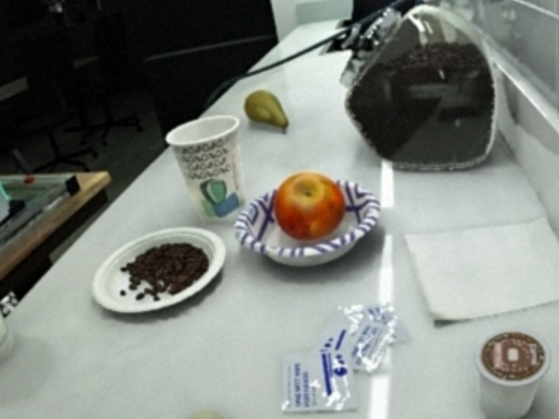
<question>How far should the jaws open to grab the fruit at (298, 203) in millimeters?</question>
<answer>74</answer>
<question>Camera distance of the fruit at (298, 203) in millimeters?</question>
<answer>469</answer>
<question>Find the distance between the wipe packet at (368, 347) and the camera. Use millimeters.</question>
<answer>339</answer>
